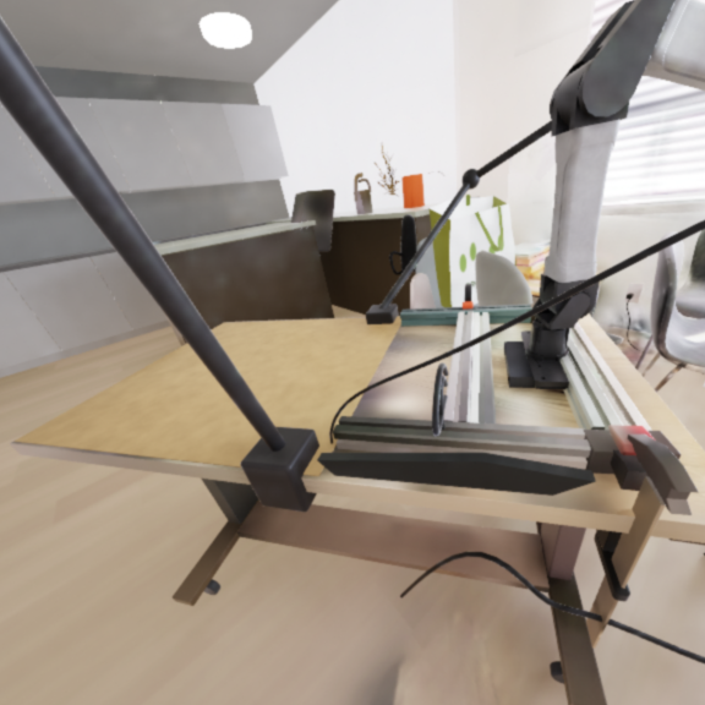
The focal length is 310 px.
Range to pixel x=92, y=416? [mm] Answer in a sentence.
I'd estimate 721 mm.
Which of the two, the chair located at x=692, y=339 or pixel x=420, y=496, is further from the camera? Tell me briefly.
The chair located at x=692, y=339, by depth.
Which is further into the scene, pixel x=404, y=523 or pixel x=268, y=408? Answer in a sentence.
Pixel x=404, y=523 is more distant.
Which would the camera see as farther away: pixel x=485, y=579 or pixel x=464, y=465? Tell me briefly.
Probably pixel x=485, y=579.
distance from pixel x=569, y=376 to the chair located at x=692, y=339? [mm] Answer in a sentence.
They're about 1034 mm apart.
How far is pixel x=464, y=465 to pixel x=404, y=523? [mm] Tell me briefly.
Around 773 mm.
Measure pixel x=485, y=579 to pixel x=420, y=496, straight line. [mm] Tell me briefly.
Roughly 656 mm.
